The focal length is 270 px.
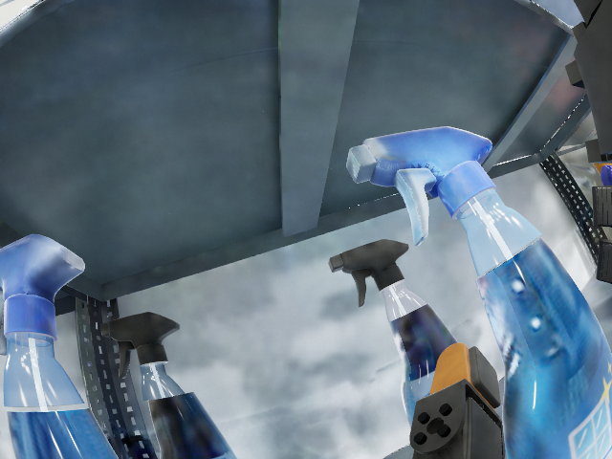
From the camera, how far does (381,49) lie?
19.9 centimetres

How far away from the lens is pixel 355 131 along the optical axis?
0.291m

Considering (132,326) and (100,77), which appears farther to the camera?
(132,326)

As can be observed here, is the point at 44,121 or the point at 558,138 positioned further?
the point at 558,138

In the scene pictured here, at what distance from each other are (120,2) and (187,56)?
65 millimetres

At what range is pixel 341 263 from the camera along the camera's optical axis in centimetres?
28.0

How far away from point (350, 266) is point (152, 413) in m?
0.246

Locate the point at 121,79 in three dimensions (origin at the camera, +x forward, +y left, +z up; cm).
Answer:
(14.2, 13.0, 10.6)

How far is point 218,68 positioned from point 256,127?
74 mm

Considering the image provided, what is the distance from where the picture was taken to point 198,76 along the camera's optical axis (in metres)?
0.170

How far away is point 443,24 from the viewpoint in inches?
7.20

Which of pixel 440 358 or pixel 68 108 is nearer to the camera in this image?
pixel 440 358

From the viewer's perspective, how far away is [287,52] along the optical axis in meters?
0.164

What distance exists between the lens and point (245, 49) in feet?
0.539

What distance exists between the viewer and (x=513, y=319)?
0.092 m

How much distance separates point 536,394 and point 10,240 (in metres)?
0.444

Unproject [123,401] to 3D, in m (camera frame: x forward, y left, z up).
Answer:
(0.290, 0.275, -0.259)
